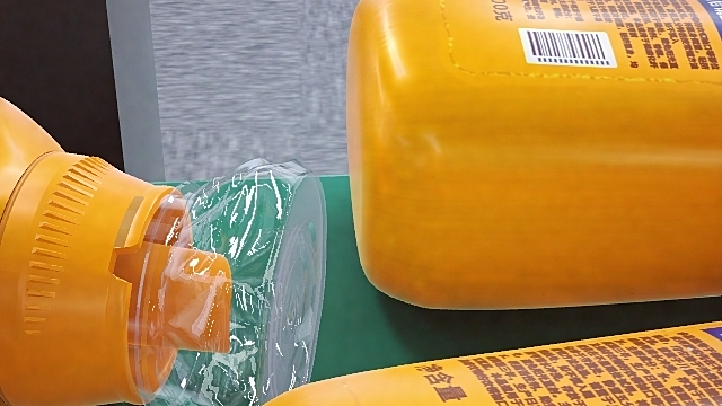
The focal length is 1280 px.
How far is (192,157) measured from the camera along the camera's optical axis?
1.799 meters

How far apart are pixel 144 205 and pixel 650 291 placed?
0.124m

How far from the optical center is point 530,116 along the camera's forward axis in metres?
0.284

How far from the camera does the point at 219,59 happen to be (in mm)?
2051

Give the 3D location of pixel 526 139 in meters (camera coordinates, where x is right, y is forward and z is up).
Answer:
(0.037, 0.284, 0.014)

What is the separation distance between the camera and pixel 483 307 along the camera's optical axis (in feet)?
1.011

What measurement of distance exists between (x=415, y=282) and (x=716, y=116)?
0.258 ft

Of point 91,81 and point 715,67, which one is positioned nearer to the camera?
point 715,67

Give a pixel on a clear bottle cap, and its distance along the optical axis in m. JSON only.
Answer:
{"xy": [230, 346], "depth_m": 0.239}

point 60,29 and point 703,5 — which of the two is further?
point 60,29

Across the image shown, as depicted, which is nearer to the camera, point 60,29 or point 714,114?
point 714,114

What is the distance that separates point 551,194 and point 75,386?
11.2 cm

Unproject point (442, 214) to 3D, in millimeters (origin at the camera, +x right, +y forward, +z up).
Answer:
(19, 289, -3)

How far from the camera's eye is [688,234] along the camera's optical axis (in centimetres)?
29.4

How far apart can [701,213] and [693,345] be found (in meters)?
0.083

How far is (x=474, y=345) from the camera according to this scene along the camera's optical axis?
1.029 ft

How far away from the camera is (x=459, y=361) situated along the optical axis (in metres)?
0.210

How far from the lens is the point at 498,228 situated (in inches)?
11.46
